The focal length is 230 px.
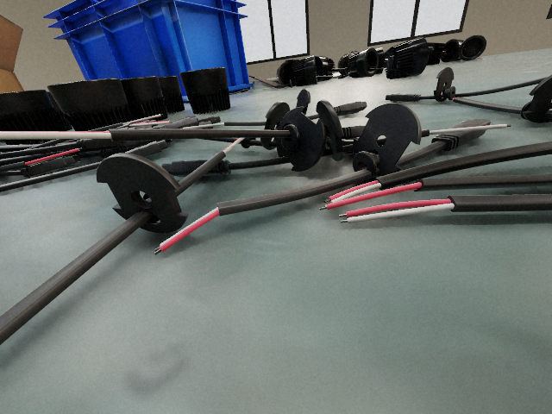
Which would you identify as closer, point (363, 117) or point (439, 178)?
point (439, 178)

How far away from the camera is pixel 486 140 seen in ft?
0.338

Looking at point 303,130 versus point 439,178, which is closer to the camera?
point 439,178

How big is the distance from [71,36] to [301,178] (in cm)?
80.3

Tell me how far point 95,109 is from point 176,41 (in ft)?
1.176

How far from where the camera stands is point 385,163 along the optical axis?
7.8 cm

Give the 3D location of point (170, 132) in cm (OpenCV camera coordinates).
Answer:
(-3.1, -2.2, 6.7)

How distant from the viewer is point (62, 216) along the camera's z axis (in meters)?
0.086

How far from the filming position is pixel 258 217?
0.070 meters

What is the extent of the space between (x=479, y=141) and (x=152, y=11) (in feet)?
1.954

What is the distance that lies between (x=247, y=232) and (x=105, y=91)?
0.247m

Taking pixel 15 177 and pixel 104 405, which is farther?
pixel 15 177

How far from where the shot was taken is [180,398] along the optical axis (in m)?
0.032

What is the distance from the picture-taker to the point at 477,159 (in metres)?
0.071

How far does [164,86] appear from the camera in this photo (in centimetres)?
34.0

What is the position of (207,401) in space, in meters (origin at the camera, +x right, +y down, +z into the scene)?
(-0.009, 0.026, 0.031)

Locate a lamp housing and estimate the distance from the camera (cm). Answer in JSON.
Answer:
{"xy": [475, 46], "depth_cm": 64.8}

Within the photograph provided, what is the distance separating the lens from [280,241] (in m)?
0.059
